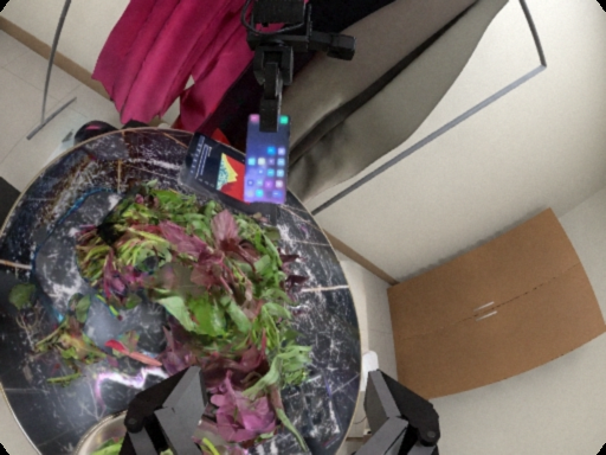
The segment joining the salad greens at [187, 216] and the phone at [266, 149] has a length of 15.8 cm.
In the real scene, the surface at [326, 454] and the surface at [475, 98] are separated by 170.4 cm, point to point.
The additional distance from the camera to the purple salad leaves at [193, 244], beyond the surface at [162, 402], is 26.9 cm.
